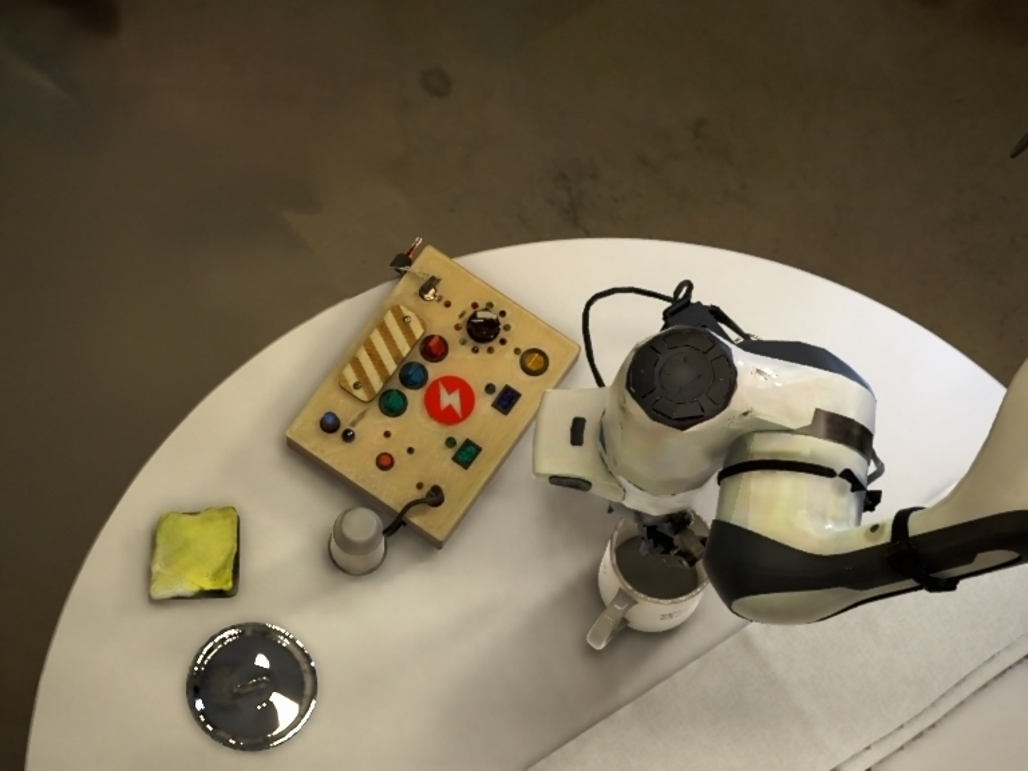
What width must the gripper clear to close on the steel lid? Tell me briefly.
The steel lid has a width of 0.10 meters.

Tell me if the wooden busy board would slide into a 0.3 meters opening without touching the sides. (Y/N)
Y

What's the depth of the wooden busy board in this frame? Tell me briefly.
Looking through the camera, the wooden busy board is about 2.25 meters away.

